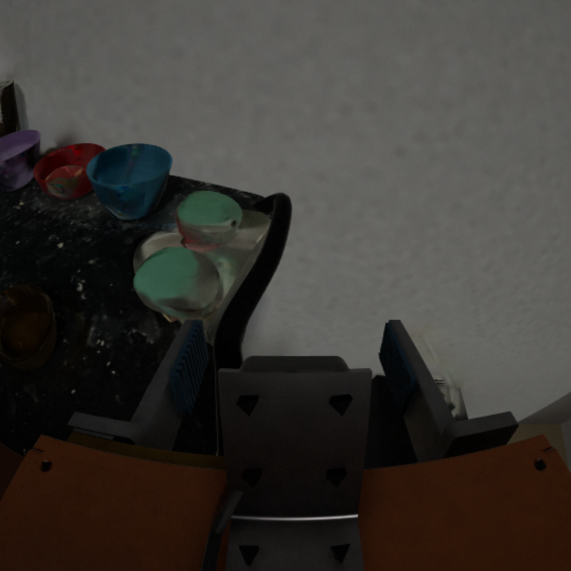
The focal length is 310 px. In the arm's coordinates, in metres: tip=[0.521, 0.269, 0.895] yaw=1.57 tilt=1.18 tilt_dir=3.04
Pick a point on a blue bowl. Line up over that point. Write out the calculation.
Blue bowl: at (113, 172)
Where the gripper would land: (221, 482)
Error right in the image ≈ -0.220 m
Error up in the image ≈ 0.265 m
Image right, in the arm's axes = (cos(yaw), sin(yaw)) = (cos(1.57), sin(1.57)) = (0.001, 1.000)
Image up, in the arm's axes = (-sin(yaw), cos(yaw)) = (-1.000, 0.001)
Move = error right * image right + error up * image up = -0.220 * (0.001, 1.000) + 0.265 * (-1.000, 0.001) = (-0.265, -0.220) m
Target = tip + move = (0.521, 0.269) + (-0.265, -0.220) = (0.256, 0.049) m
Length of the move = sqrt((-0.265)^2 + (-0.220)^2) = 0.344 m
Lined up before moving (within 0.02 m)? 0.344 >= 0.02, so no
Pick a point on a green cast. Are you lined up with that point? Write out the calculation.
Green cast: at (170, 275)
Where the gripper would land: (221, 482)
Error right in the image ≈ -0.083 m
Error up in the image ≈ 0.082 m
Image right, in the arm's axes = (cos(yaw), sin(yaw)) = (cos(1.57), sin(1.57)) = (0.001, 1.000)
Image up, in the arm's axes = (-sin(yaw), cos(yaw)) = (-1.000, 0.001)
Move = error right * image right + error up * image up = -0.083 * (0.001, 1.000) + 0.082 * (-1.000, 0.001) = (-0.082, -0.083) m
Target = tip + move = (0.521, 0.269) + (-0.082, -0.083) = (0.439, 0.186) m
Length of the move = sqrt((-0.082)^2 + (-0.083)^2) = 0.117 m
Lined up (within 0.02 m)? 0.117 >= 0.02, so no
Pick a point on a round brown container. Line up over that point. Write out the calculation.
Round brown container: at (19, 331)
Where the gripper would land: (221, 482)
Error right in the image ≈ -0.236 m
Error up in the image ≈ 0.031 m
Image right, in the arm's axes = (cos(yaw), sin(yaw)) = (cos(1.57), sin(1.57)) = (0.001, 1.000)
Image up, in the arm's axes = (-sin(yaw), cos(yaw)) = (-1.000, 0.001)
Move = error right * image right + error up * image up = -0.236 * (0.001, 1.000) + 0.031 * (-1.000, 0.001) = (-0.031, -0.236) m
Target = tip + move = (0.521, 0.269) + (-0.031, -0.236) = (0.490, 0.033) m
Length of the move = sqrt((-0.031)^2 + (-0.236)^2) = 0.238 m
Lined up before moving (within 0.02 m)? 0.238 >= 0.02, so no
